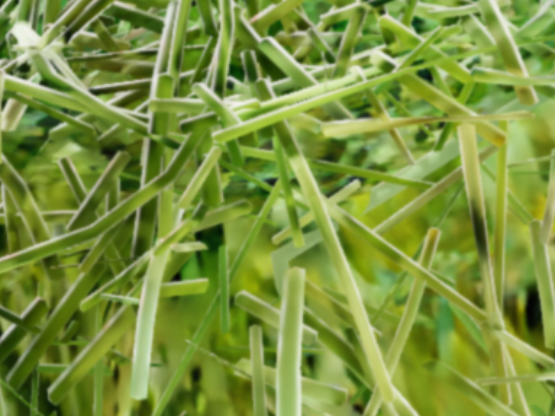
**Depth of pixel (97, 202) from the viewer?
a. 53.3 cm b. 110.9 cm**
a. 53.3 cm

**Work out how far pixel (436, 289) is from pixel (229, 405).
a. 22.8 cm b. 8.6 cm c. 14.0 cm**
b. 8.6 cm

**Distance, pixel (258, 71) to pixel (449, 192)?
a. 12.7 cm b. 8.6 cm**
b. 8.6 cm

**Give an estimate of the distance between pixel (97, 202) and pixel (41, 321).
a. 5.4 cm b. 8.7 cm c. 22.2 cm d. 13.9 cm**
a. 5.4 cm

